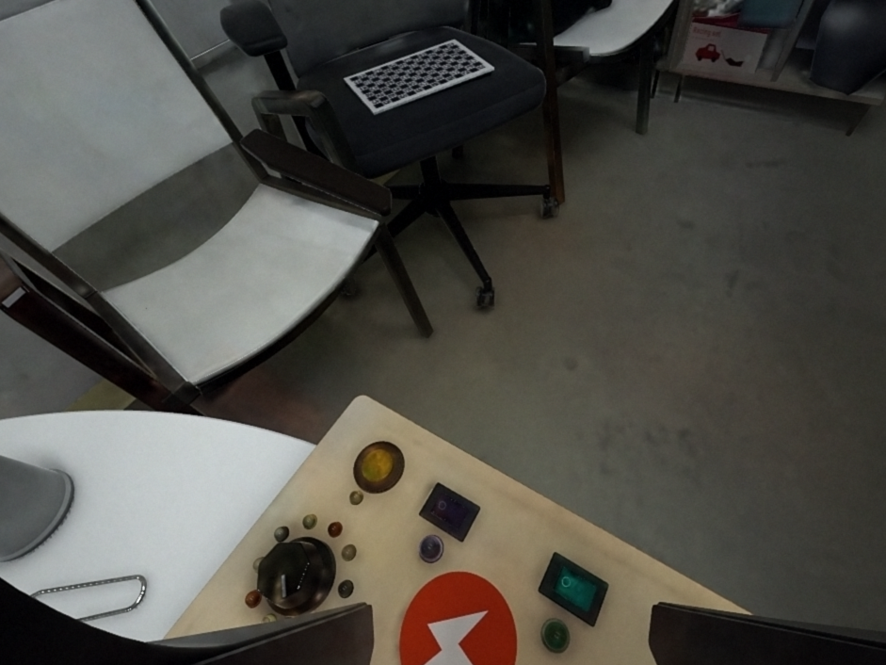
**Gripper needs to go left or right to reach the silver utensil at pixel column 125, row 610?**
left

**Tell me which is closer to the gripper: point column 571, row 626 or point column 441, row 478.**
point column 571, row 626

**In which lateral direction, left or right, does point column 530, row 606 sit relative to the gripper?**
right

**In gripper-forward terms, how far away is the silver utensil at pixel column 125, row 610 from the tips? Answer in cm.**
7.7 cm

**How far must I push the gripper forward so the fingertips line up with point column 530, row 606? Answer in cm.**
4.6 cm

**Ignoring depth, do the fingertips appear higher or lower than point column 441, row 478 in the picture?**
lower

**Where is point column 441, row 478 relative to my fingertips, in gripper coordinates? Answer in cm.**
left by 2.2 cm, down by 1.6 cm, forward by 8.4 cm

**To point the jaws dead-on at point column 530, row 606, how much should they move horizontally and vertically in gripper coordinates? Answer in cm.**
right by 1.2 cm, down by 4.4 cm

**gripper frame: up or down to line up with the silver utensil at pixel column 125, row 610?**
down

